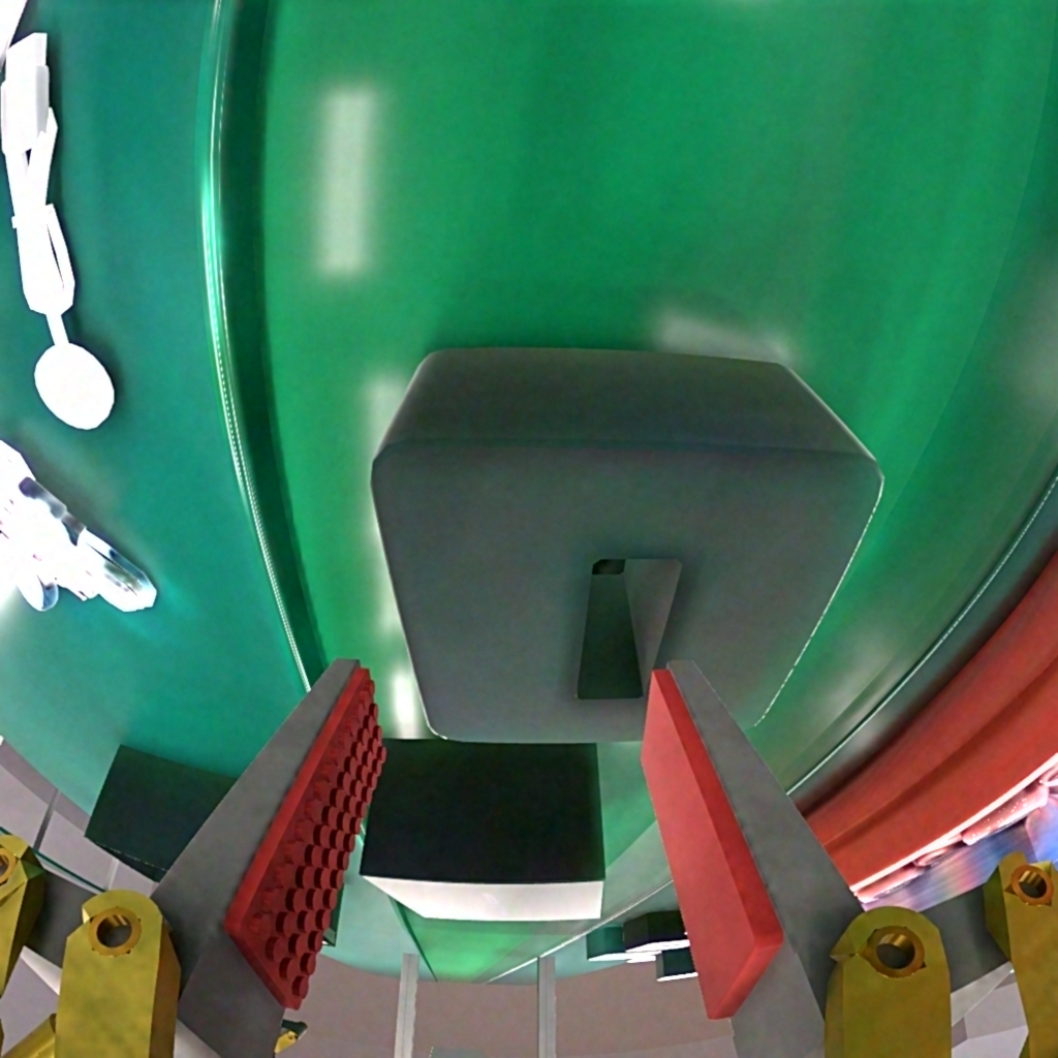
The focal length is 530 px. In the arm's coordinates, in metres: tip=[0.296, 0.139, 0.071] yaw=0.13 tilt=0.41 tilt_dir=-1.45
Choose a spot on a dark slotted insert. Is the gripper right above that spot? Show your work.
Dark slotted insert: pixel (747, 574)
Going straight down, the gripper lands at: (516, 607)
Error right in the image ≈ 0.050 m
Error up in the image ≈ 0.011 m
Image right, in the arm's axes = (cos(yaw), sin(yaw)) = (cos(0.13), sin(0.13)) = (0.992, 0.130)
Image up, in the arm's axes = (-sin(yaw), cos(yaw)) = (-0.130, 0.992)
Move = error right * image right + error up * image up = 0.050 * (0.992, 0.130) + 0.011 * (-0.130, 0.992) = (0.048, 0.017) m
New position = tip + move = (0.296, 0.139) + (0.048, 0.017) = (0.344, 0.156) m
Distance to move = sqrt(0.048^2 + 0.017^2) = 0.051 m
Lined up (within 0.02 m)? 0.051 >= 0.02, so no
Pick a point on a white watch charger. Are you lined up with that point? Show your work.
White watch charger: pixel (71, 392)
Going straight down, the gripper lands at: (516, 607)
Error right in the image ≈ -0.125 m
Error up in the image ≈ 0.049 m
Image right, in the arm's axes = (cos(yaw), sin(yaw)) = (cos(0.13), sin(0.13)) = (0.992, 0.130)
Image up, in the arm's axes = (-sin(yaw), cos(yaw)) = (-0.130, 0.992)
Move = error right * image right + error up * image up = -0.125 * (0.992, 0.130) + 0.049 * (-0.130, 0.992) = (-0.130, 0.032) m
New position = tip + move = (0.296, 0.139) + (-0.130, 0.032) = (0.166, 0.171) m
Distance to move = sqrt((-0.130)^2 + 0.032^2) = 0.134 m
Lined up (within 0.02 m)? 0.134 >= 0.02, so no
